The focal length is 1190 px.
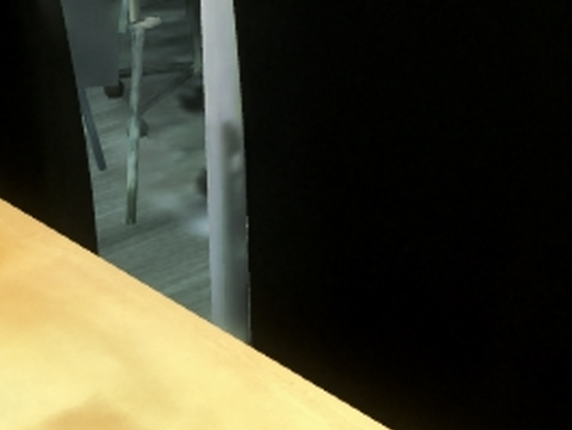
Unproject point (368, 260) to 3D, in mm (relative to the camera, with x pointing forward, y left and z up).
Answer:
(890, -61, -34)

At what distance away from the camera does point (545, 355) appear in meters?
0.79

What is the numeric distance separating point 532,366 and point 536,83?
0.672 feet

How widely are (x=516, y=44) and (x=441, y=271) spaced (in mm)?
197

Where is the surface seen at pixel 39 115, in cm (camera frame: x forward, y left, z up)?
(88.5, 17.9, 7.2)

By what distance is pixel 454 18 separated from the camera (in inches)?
29.04

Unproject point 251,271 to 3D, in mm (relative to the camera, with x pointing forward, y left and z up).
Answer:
(999, 29, -47)

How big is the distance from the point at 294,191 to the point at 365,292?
9.4 centimetres

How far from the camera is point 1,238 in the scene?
2.146 ft

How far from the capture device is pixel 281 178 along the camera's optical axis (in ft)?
2.99

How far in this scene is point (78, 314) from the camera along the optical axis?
0.58 meters

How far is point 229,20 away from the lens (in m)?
1.03

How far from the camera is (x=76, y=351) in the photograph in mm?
549

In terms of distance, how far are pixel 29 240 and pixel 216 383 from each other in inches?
7.05

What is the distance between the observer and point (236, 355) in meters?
0.54

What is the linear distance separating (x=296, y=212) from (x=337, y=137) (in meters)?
0.09

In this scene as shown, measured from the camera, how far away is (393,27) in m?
0.77

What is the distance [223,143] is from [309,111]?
0.793 ft
